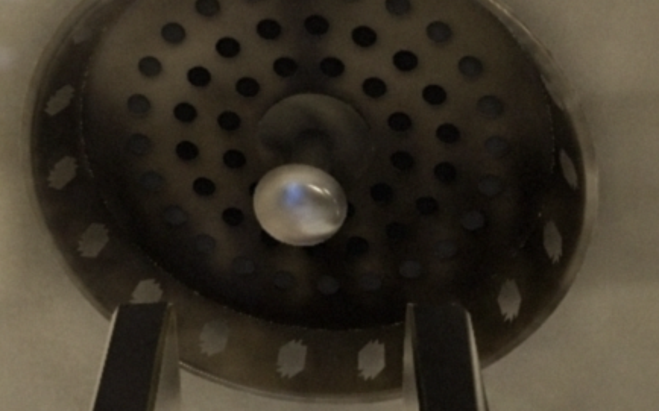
Question: Taking depth into account, what's the distance between the metal sink strainer at (x=315, y=105) and the surface at (x=445, y=196) (millimetres)?
Answer: approx 25 mm

Question: Taking depth into account, what's the distance between the surface at (x=562, y=264) and the surface at (x=463, y=395) (millimetres)?
Answer: approx 62 mm

Question: Taking depth into account, what's the distance between the surface at (x=451, y=2) and the surface at (x=512, y=94) (millimetres)?
Answer: approx 17 mm

Question: Taking depth into account, what's the distance between the surface at (x=444, y=46) and the surface at (x=510, y=285) (millimetres)?
Answer: approx 58 mm

